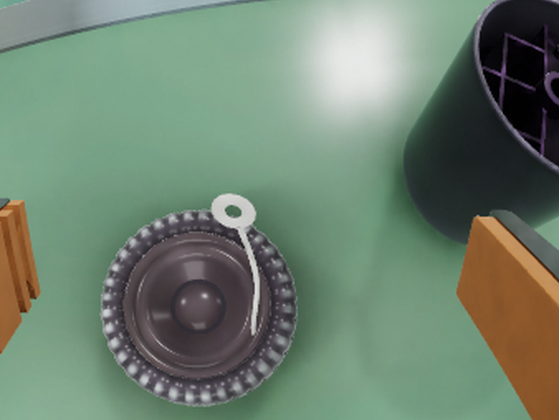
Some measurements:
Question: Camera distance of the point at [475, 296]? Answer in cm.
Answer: ~6.9 cm

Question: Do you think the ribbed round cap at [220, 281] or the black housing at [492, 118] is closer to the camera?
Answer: the black housing

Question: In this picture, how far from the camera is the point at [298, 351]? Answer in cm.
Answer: ~16.2 cm

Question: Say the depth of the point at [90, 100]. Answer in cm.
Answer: ~18.7 cm

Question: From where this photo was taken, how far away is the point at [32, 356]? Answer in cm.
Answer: ~15.5 cm

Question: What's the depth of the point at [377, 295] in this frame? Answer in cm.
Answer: ~17.0 cm

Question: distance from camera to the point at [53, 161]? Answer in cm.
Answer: ~17.8 cm

